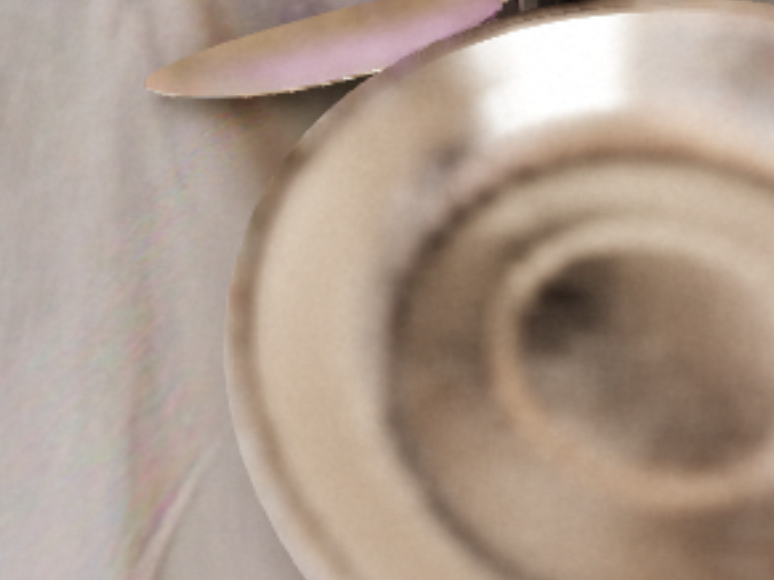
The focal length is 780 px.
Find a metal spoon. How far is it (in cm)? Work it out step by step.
Position in the image: (307, 65)
Opposite edges: (151, 92), (502, 5)
Size in the image = √((502 - 151)² + (92 - 5)²) = 362 px
True size ≈ 10.5 cm
Depth = focal length × true size / size in the image = 780 × 10.5 / 362 = 22.6 cm
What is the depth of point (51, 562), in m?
0.141
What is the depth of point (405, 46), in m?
0.228
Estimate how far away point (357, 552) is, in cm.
10.8
